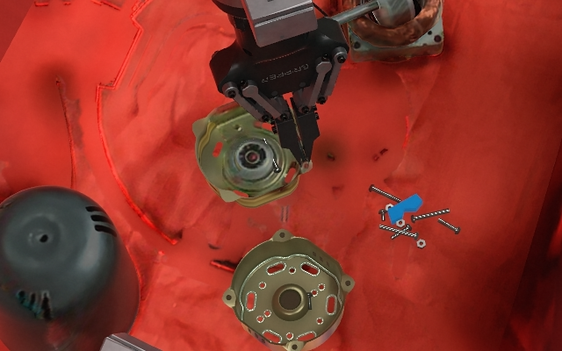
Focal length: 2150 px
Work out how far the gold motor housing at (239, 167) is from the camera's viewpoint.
It's 5.2 feet away.
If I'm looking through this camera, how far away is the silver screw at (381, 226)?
5.1 feet or so.
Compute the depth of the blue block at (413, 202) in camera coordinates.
Roughly 5.1 feet.
